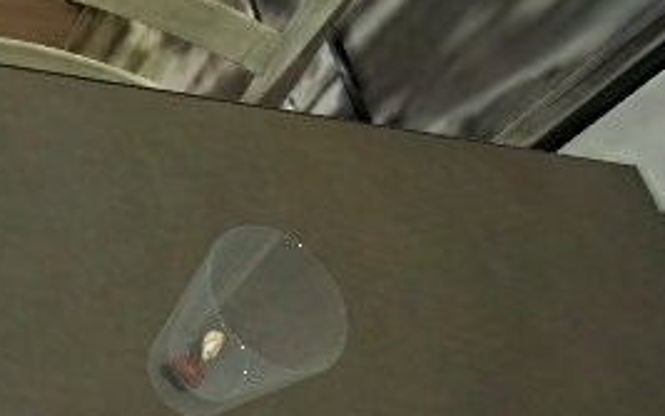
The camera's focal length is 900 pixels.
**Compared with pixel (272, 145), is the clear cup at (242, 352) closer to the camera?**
Yes.

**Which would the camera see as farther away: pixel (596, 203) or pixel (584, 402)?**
Pixel (596, 203).

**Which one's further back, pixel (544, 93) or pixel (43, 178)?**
Pixel (544, 93).

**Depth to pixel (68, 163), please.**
19.0 in.

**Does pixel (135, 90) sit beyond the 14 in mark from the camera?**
Yes.

